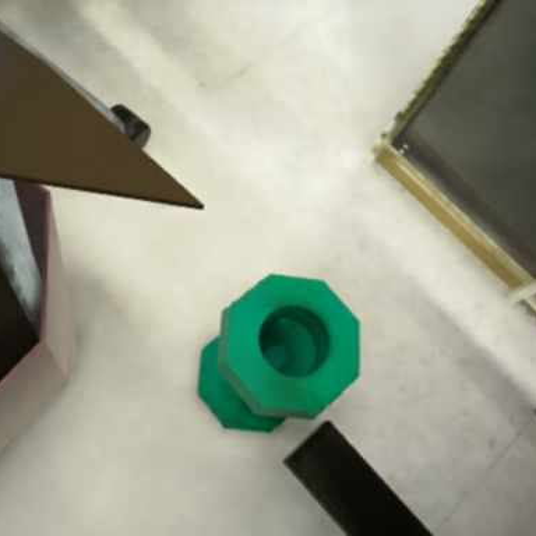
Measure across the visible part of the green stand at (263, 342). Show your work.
Physical size ≈ 12.3 cm
Endpoints: (229, 304), (323, 410)
Size in pixels = √((323 − 229)² + (410 − 304)²) = 142 px
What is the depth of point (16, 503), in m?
0.664
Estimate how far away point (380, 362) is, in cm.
77.3
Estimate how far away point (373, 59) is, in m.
0.929
